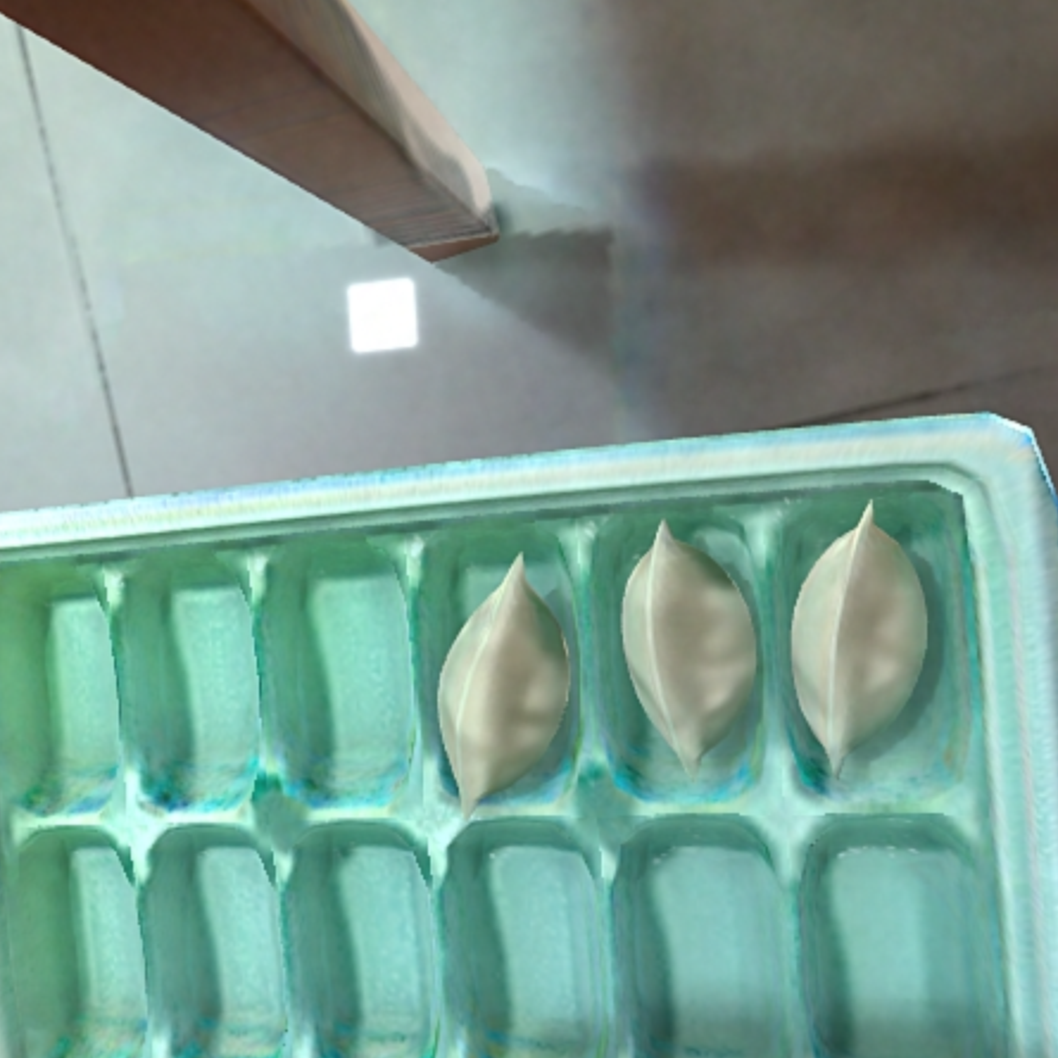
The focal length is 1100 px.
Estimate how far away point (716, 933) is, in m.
0.232
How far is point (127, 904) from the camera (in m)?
0.271
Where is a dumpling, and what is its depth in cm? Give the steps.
Location: (697, 640)
Endpoints: (660, 525), (715, 746)
Span in pixels = sqrt((715 - 660)**2 + (746 - 525)**2) = 228 px
Real span ~ 4.5 cm
Distance from the camera = focal length * real span / span in pixels = 1100 * 4.5 / 228 = 21.7 cm
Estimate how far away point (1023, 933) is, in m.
0.197
